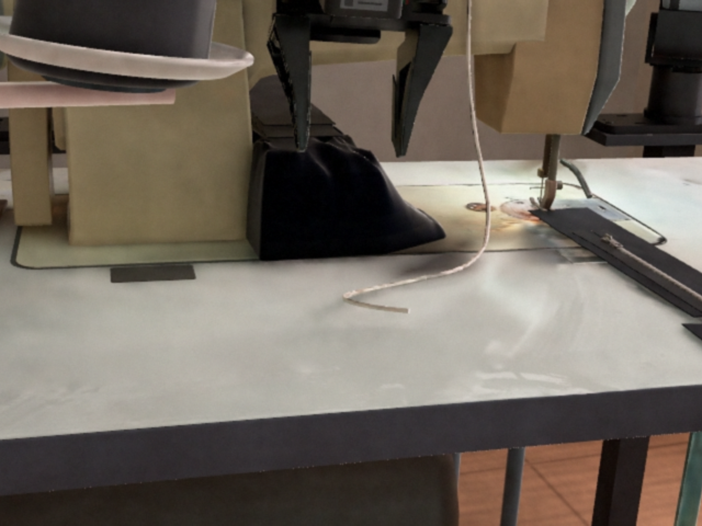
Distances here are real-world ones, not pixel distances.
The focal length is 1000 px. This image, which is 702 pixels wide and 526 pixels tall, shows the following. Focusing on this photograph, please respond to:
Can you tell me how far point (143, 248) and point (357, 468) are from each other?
23.6 centimetres

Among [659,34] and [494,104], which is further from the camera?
[659,34]

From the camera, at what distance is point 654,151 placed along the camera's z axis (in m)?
1.171

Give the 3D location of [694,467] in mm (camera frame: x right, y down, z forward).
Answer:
(502, 299, 1454)

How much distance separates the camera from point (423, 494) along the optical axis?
0.612 m

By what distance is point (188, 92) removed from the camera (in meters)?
0.706

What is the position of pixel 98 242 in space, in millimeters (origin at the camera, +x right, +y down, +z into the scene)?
(-184, -15, 726)

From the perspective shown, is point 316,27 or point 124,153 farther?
point 124,153

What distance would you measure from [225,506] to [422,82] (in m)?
0.279

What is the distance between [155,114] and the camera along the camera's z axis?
70.6 centimetres

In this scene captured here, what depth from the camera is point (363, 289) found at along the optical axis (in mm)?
649

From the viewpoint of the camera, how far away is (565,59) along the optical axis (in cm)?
76.7

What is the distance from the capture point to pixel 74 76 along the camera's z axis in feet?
1.430

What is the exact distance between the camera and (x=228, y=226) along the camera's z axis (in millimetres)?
746

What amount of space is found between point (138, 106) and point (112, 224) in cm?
8.8

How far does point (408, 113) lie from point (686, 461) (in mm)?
1343
